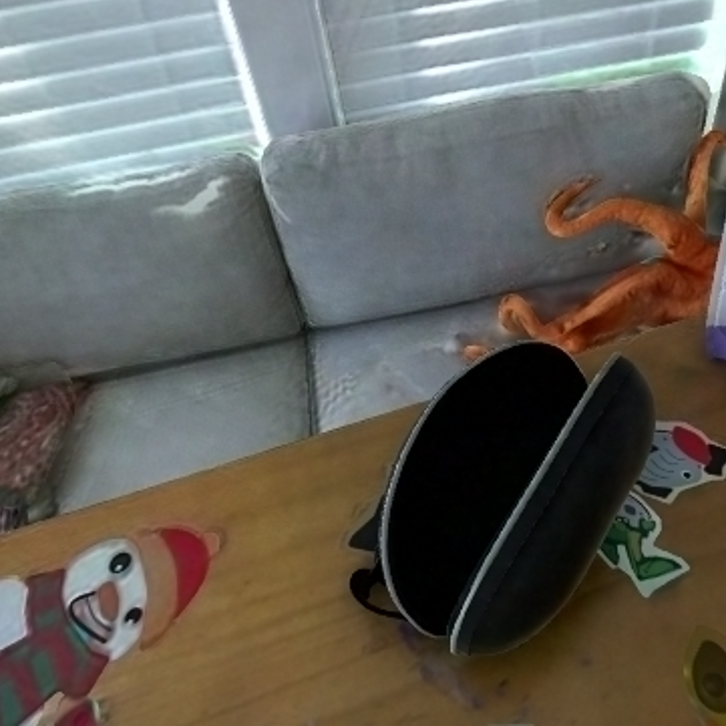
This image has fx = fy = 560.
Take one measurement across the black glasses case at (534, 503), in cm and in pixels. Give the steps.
True size ≈ 9.0 cm
Edges: (408, 433), (603, 541)
Apparent size = √((603 - 408)² + (541 - 433)²) = 223 px
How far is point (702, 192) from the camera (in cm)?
104.1
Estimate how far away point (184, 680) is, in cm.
24.3
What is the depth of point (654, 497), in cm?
28.1
